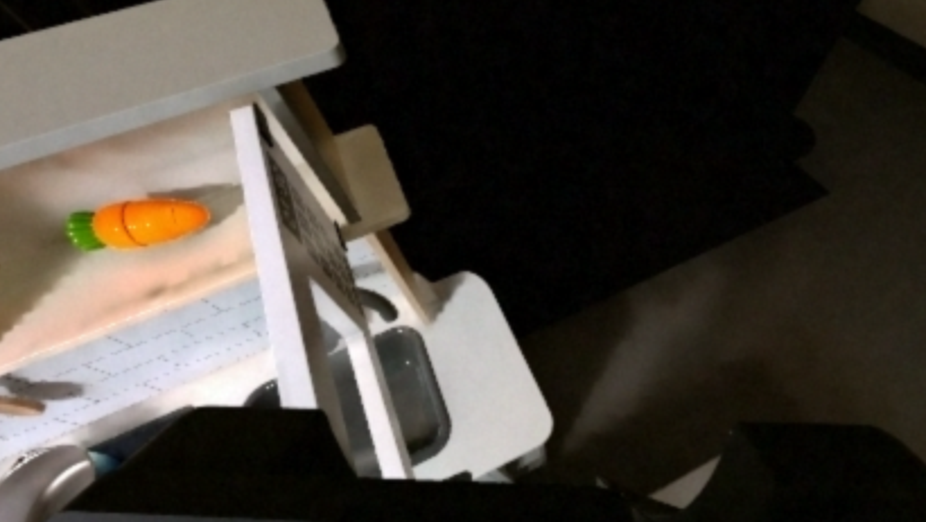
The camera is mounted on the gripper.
How far does the orange carrot at (150,227) lie from the point of view of this shot? A rough figure will do.
Answer:
It's roughly 12 inches from the lens.
If I'm looking through this camera, how far away is the microwave door at (285,233)? A rough figure will do.
Answer:
Approximately 7 inches.
Find the distance between the spot at (25,118) and the camera. A rough figure will do.
Answer:
I'd estimate 8 inches.
Q: Based on the wrist camera image, which vertical direction must the end effector shift to point directly at the microwave door at (285,233)?
Answer:
Camera frame says up.
How far should the hand move laterally to line up with the orange carrot at (150,227)? A rough figure will do.
Answer:
12 inches left, approximately.
State the distance between the gripper fingertips and the spot at (527,416). A rough figure will do.
Answer:
That's about 14 inches.
How far is the spot at (197,141) from the end effector fingertips? A rough figure will do.
Answer:
My estimate: 14 inches.
